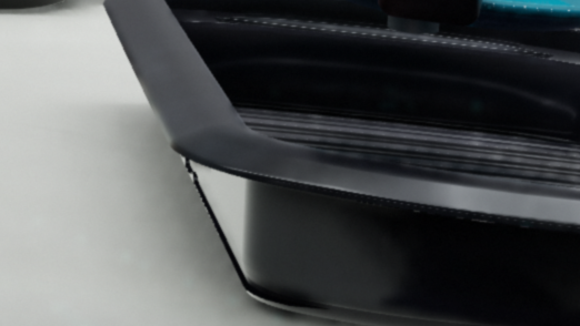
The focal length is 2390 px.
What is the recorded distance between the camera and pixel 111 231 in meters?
0.481

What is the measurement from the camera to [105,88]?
0.643 metres

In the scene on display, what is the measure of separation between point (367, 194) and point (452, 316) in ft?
0.115

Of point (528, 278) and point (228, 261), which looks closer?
point (528, 278)

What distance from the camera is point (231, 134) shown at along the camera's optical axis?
1.400ft

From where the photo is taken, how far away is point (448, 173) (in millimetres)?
414

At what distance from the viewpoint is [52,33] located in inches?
28.52

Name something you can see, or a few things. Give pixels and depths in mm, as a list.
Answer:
- teal plate (555, 7): 527 mm
- black tray (342, 175): 412 mm

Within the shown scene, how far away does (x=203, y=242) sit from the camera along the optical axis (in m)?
0.482

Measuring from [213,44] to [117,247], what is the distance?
0.536ft

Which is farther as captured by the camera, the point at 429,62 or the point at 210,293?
the point at 429,62

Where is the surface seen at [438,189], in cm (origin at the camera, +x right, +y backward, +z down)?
(2.5, -40.9, 0.4)

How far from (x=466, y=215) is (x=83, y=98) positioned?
23.6 cm

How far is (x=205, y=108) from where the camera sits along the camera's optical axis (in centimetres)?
45.0

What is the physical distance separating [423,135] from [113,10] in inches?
3.55

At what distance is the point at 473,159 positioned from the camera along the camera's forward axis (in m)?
0.589

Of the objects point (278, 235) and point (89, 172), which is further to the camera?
point (89, 172)

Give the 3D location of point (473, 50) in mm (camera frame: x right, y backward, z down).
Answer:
(49, -638, -30)
